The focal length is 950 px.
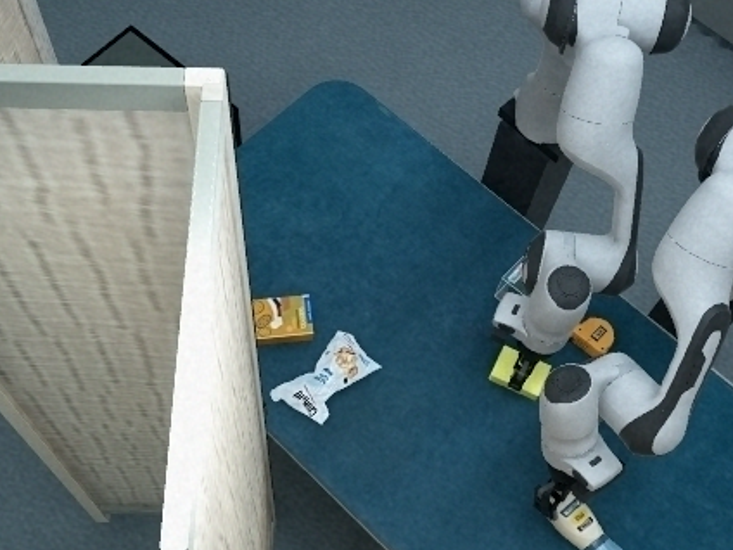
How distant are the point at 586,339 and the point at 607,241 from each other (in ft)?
1.018

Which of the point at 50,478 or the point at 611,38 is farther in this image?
the point at 50,478

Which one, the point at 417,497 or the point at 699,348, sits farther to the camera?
the point at 417,497

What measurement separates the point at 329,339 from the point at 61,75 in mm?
1082

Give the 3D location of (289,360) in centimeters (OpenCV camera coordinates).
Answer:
(-15.0, 16.7, 184.2)

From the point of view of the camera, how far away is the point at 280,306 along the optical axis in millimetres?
1861

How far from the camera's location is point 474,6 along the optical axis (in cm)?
324.2

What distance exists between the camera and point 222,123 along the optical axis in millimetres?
846

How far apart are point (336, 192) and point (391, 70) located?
1.184 metres

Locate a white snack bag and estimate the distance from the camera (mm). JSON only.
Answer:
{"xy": [344, 364], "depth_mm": 1812}

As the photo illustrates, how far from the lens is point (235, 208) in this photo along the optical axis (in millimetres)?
1006

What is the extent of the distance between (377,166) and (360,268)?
0.249 m

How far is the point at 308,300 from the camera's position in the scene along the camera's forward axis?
1.872 m

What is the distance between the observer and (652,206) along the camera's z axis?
2.919 m

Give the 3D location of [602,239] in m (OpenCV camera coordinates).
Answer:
(0.387, -0.056, 1.613)

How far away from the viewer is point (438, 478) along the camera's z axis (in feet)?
5.745

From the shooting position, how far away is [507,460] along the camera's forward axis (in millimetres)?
1775

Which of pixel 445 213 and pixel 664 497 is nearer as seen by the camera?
pixel 664 497
